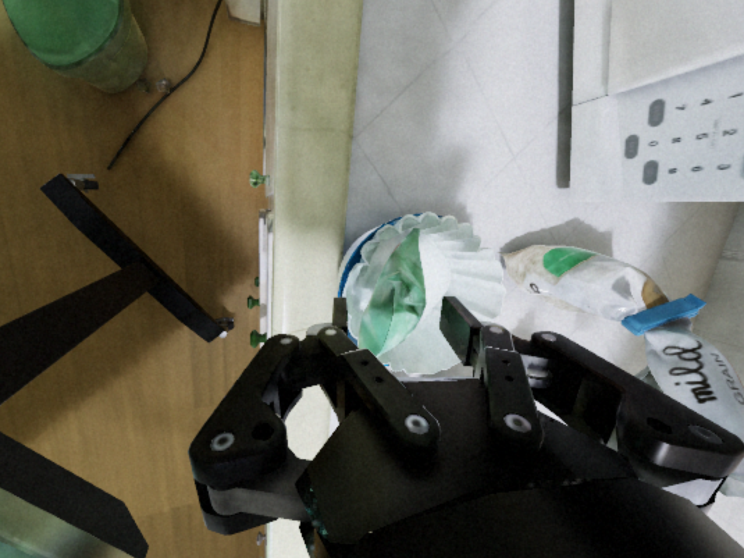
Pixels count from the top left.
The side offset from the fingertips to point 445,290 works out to 6.4 cm right.
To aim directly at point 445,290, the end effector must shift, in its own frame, down.
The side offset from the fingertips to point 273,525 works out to 9.6 cm left.
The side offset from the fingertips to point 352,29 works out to 2.0 cm left.
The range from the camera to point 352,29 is 20.4 cm.
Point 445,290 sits 25.7 cm from the camera.
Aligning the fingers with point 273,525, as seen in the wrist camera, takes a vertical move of 24.9 cm down.
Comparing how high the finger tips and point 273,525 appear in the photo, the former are higher.
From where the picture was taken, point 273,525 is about 28.8 cm away.
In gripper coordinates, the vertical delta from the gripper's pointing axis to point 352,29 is 17.1 cm up.
